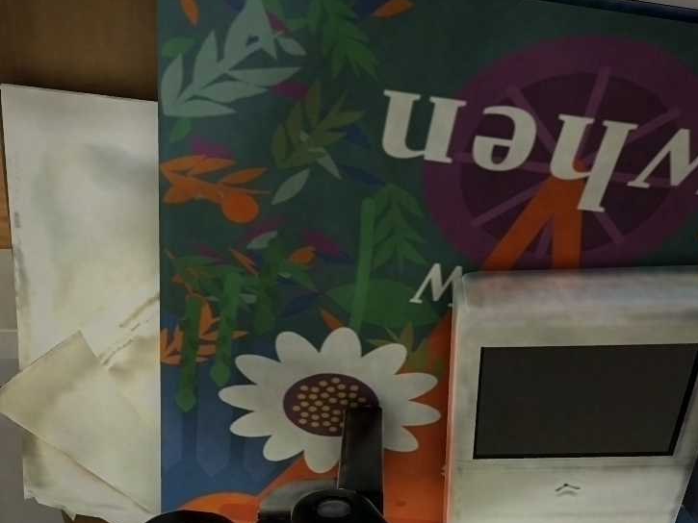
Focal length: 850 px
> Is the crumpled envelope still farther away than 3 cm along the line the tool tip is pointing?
Yes
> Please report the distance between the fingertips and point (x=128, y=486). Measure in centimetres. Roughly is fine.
12 cm
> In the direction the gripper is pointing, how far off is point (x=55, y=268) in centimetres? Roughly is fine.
2 cm
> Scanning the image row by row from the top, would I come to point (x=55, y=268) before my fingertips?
Yes
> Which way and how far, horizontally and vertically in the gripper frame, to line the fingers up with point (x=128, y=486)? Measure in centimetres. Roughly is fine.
Left by 10 cm, down by 4 cm
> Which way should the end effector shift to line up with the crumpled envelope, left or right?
Left
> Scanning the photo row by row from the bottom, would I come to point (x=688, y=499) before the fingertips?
Yes
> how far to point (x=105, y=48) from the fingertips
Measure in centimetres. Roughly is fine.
11 cm
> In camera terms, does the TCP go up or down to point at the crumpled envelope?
Down
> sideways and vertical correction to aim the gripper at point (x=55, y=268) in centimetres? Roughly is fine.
Left by 10 cm, up by 3 cm
